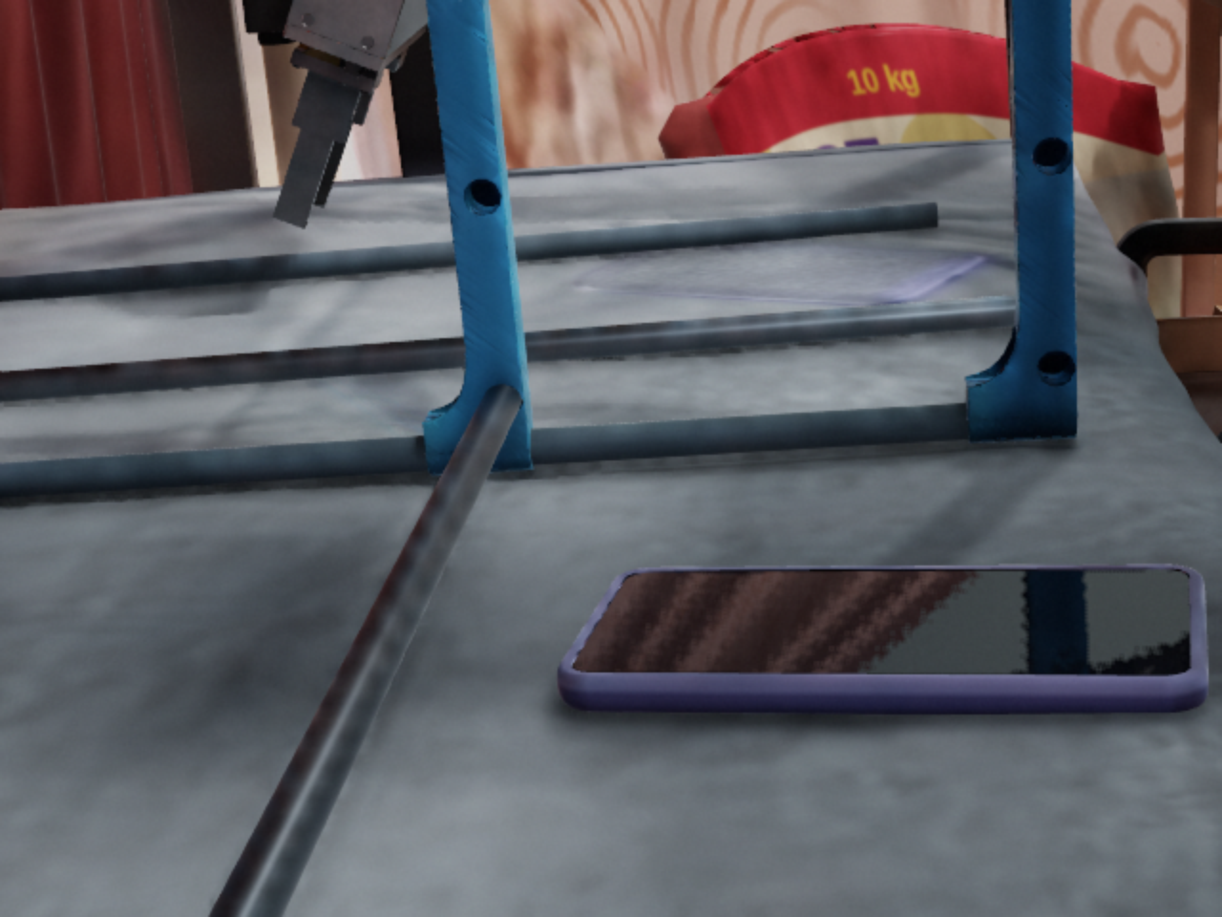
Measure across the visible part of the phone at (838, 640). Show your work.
Actual size ≈ 15.9 cm
Endpoints: (573, 642), (1206, 638)
Apparent size = √((1206 − 573)² + (642 − 638)²) = 633 px
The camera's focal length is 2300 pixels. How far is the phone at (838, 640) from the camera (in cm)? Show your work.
Depth = focal length × actual size / apparent size = 2300 × 15.9 / 633 = 57.8 cm
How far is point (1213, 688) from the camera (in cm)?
55.5
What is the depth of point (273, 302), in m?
1.068
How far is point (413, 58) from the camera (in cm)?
132.8
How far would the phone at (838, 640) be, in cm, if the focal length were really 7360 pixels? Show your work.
Depth = focal length × actual size / apparent size = 7360 × 15.9 / 633 = 184.9 cm
